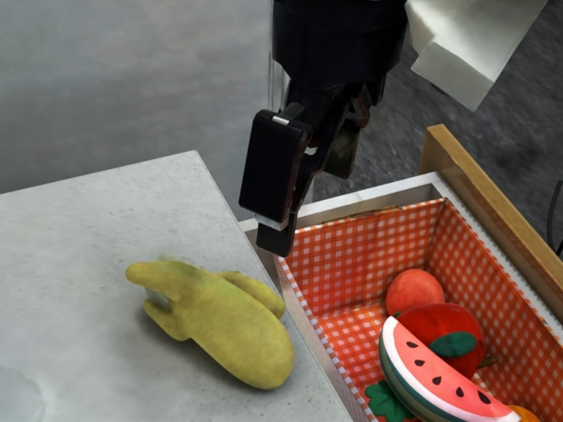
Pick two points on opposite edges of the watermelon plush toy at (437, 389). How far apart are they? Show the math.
True span: about 4.8 cm
Edge pixels: (416, 417), (454, 369)
Span in the image = sqrt((454 - 416)^2 + (417 - 369)^2) = 61 px
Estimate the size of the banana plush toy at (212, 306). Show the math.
True span: about 12.3 cm
Edge pixels: (140, 262), (294, 357)
Span in the image = sqrt((294 - 140)^2 + (357 - 262)^2) = 181 px
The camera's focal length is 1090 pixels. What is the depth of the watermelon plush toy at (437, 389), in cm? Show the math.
Distance from the camera = focal length * true span / span in the image = 1090 * 4.8 / 61 = 85.8 cm
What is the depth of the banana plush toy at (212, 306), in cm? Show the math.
Distance from the camera = focal length * true span / span in the image = 1090 * 12.3 / 181 = 74.1 cm
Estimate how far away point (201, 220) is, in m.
0.87
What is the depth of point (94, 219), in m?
0.87
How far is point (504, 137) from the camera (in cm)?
238.9
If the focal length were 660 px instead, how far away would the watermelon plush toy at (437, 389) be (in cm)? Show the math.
Distance from the camera = focal length * true span / span in the image = 660 * 4.8 / 61 = 51.9 cm
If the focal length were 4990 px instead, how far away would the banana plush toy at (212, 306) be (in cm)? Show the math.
Distance from the camera = focal length * true span / span in the image = 4990 * 12.3 / 181 = 339.1 cm
